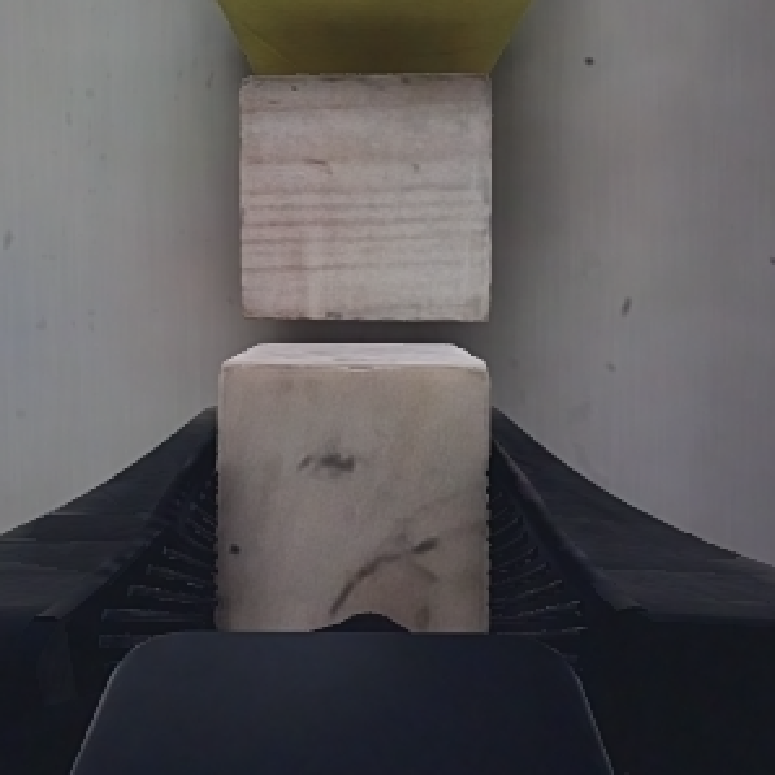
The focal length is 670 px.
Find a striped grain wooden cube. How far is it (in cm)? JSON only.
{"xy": [383, 240], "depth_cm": 13.4}
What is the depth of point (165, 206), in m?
0.185
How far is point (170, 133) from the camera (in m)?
0.184
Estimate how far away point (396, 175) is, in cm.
13.3
